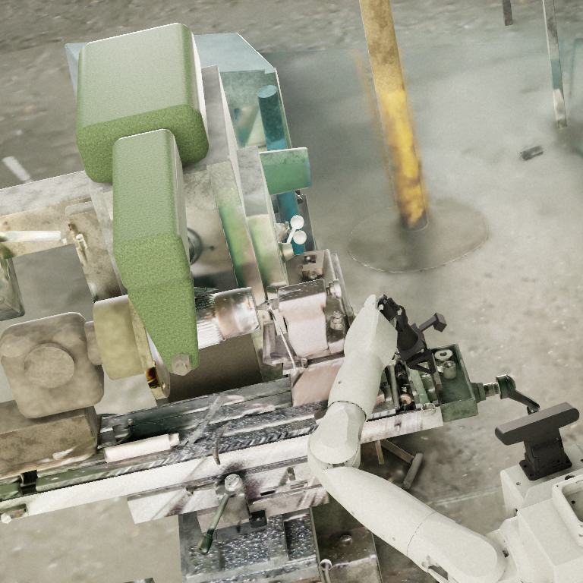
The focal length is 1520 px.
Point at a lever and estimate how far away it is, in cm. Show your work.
Location: (206, 542)
Edge pixels: (200, 553), (229, 495)
Apparent size = sqrt((229 - 200)^2 + (553 - 495)^2) = 65 px
True size ≈ 15.5 cm
Distance = focal length * true size / apparent size = 1520 * 15.5 / 65 = 362.5 cm
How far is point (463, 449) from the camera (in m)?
5.105
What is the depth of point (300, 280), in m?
4.364
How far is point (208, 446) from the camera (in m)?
3.782
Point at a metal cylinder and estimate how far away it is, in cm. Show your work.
Location: (157, 445)
Edge pixels: (104, 455), (179, 439)
Apparent size = sqrt((179 - 104)^2 + (455 - 439)^2) = 77 px
True size ≈ 19.3 cm
Distance = focal length * true size / apparent size = 1520 * 19.3 / 77 = 381.0 cm
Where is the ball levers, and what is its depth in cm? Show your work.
Location: (285, 247)
Edge pixels: (282, 261), (296, 215)
Apparent size = sqrt((296 - 282)^2 + (261 - 215)^2) = 48 px
True size ≈ 13.0 cm
Distance = focal length * true size / apparent size = 1520 * 13.0 / 48 = 411.7 cm
